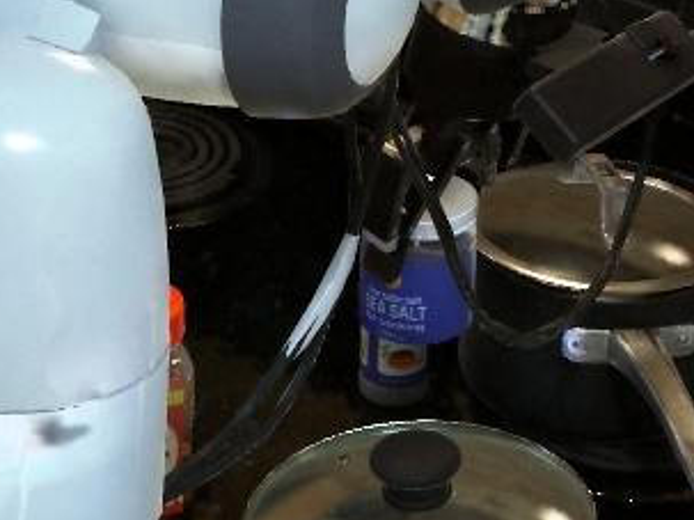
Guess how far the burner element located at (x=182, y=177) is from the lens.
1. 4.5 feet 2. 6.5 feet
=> 2.
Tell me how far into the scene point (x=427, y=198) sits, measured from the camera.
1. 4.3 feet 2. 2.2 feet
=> 1.
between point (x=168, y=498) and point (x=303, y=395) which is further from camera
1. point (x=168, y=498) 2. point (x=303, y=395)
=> 2.
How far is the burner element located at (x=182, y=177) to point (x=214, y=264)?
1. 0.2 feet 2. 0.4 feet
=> 2.
